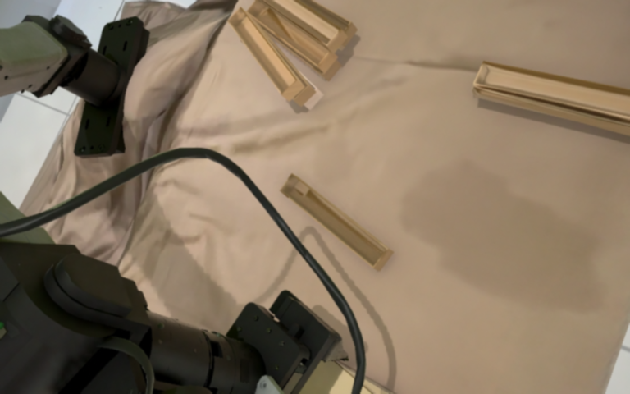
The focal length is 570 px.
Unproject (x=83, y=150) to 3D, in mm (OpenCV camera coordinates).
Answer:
(-305, -61, 747)

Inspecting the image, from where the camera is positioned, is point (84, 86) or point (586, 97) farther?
point (84, 86)

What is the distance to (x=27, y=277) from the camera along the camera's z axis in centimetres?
26.7

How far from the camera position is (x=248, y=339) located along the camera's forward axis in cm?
41.4

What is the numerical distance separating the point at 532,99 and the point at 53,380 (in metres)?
0.384

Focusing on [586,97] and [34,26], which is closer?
[586,97]

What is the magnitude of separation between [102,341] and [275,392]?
5.28 inches

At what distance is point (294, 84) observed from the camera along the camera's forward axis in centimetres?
56.5

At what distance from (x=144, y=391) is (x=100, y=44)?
63.8 cm

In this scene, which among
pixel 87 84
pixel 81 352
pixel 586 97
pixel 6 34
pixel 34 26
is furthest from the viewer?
pixel 87 84

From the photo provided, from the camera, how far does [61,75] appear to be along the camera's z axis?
2.172ft

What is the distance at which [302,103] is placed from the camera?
59.0 centimetres

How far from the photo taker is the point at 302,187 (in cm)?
58.2

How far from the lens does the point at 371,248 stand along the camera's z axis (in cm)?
52.7

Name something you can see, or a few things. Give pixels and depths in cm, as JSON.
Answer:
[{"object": "folded tray", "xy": [309, 17], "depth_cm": 59.8}]

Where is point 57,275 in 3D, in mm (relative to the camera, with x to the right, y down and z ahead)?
(-123, 37, 271)

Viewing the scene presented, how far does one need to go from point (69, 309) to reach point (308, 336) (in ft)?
0.602

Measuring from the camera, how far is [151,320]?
326 mm
